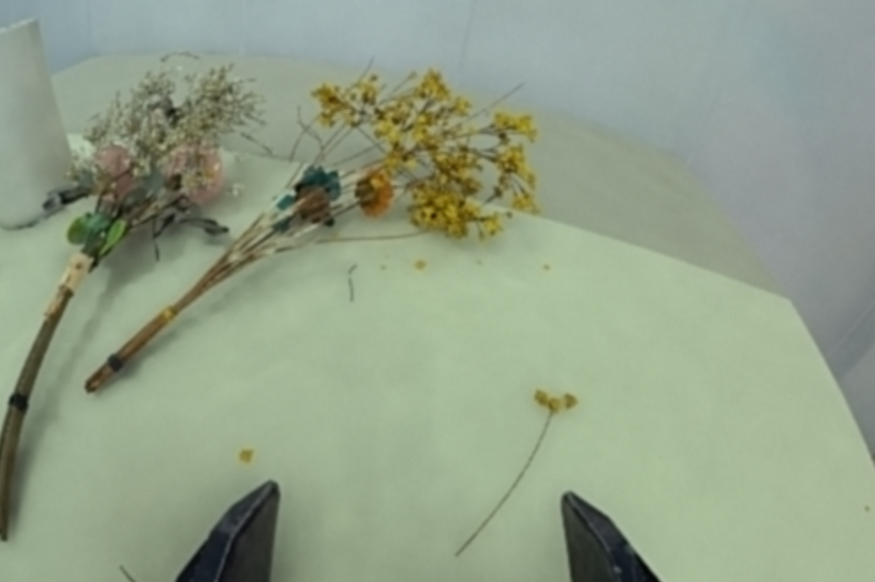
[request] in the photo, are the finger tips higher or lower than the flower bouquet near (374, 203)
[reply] Lower.
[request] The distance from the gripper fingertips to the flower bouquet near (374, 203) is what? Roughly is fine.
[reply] Roughly 19 centimeters.
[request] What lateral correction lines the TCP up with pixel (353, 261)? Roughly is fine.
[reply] Left: 4 centimeters.
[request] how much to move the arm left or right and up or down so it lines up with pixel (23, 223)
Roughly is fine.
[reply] Left: 28 centimeters, up: 6 centimeters.
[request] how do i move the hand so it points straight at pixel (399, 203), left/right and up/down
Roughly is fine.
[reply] Left: 2 centimeters, up: 3 centimeters.
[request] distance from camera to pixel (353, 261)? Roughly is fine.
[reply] Roughly 23 centimeters.
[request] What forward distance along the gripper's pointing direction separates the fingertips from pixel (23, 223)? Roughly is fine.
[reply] Roughly 12 centimeters.
